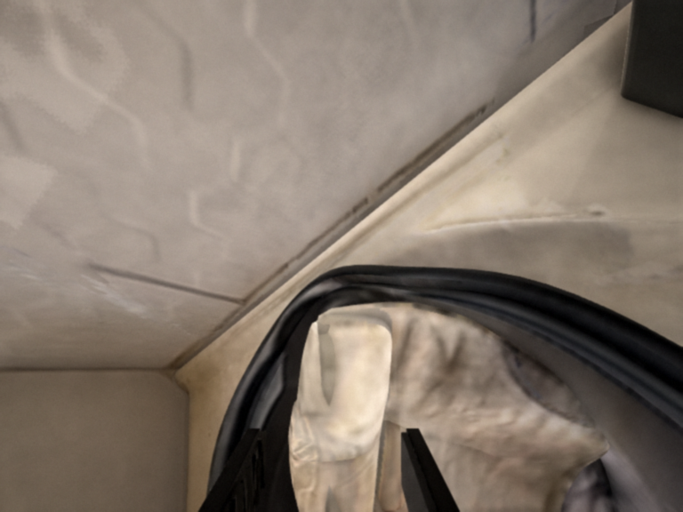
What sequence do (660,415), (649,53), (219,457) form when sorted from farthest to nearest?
1. (219,457)
2. (649,53)
3. (660,415)

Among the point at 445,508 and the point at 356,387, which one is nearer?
the point at 445,508

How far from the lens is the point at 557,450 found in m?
0.141

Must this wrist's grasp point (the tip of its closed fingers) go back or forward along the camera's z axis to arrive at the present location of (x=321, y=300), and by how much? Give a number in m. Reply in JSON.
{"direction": "forward", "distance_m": 0.035}

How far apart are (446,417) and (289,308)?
0.122 meters

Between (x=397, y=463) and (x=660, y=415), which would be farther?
(x=397, y=463)

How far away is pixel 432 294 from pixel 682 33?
158 millimetres

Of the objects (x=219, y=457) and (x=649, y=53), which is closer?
(x=649, y=53)

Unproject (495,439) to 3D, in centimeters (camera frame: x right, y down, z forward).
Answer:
(9.5, 11.3, 15.0)

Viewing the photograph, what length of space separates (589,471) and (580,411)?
0.359 ft

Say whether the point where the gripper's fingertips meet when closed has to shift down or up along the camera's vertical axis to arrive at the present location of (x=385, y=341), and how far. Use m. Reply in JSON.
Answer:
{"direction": "up", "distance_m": 0.059}

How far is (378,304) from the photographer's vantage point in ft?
0.448

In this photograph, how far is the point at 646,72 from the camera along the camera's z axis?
131mm

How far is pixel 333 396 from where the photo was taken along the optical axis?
0.130 metres

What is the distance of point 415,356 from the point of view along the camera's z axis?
142 mm

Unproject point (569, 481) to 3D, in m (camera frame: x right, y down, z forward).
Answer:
(0.147, 0.146, 0.158)

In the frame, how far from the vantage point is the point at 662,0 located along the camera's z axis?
105 mm

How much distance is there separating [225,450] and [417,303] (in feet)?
0.534

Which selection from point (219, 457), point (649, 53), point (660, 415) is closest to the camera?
point (660, 415)

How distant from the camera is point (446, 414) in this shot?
155 mm

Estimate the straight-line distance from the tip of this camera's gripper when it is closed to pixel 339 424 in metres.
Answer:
0.015

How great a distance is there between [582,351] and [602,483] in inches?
6.92

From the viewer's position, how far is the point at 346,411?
13.1cm

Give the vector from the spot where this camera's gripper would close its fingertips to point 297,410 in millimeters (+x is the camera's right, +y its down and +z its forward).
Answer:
(-21, -16, 13)

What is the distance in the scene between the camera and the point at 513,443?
148 mm

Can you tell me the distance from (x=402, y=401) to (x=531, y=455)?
0.082m

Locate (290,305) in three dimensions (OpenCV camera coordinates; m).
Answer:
(-0.033, 0.032, 0.160)
